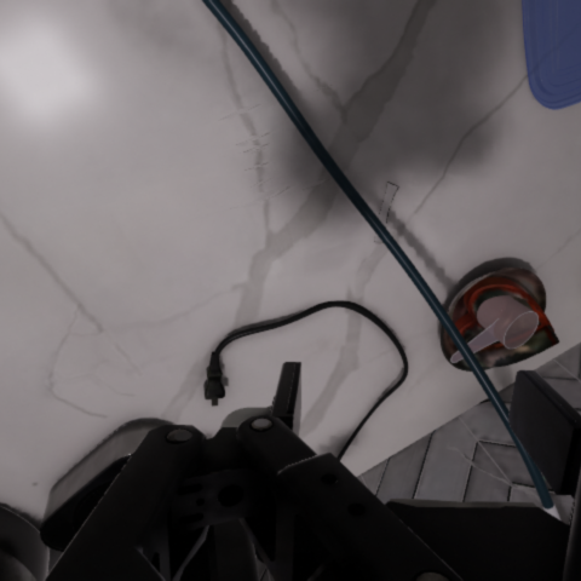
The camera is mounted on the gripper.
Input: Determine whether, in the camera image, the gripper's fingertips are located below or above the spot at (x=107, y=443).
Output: Above.
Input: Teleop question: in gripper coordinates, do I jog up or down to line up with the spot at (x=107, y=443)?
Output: Down.
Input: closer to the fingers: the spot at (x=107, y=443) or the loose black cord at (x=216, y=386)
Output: The loose black cord at (x=216, y=386).
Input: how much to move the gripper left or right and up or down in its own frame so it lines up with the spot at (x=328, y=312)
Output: Left: 28 mm / down: 75 mm.
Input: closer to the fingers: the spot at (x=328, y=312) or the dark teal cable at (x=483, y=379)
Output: The dark teal cable at (x=483, y=379).
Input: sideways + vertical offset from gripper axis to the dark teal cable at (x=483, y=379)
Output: Right: 93 mm / down: 90 mm.
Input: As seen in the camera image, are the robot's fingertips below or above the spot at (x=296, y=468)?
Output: Above.
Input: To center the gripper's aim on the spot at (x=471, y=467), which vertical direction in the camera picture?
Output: Down.
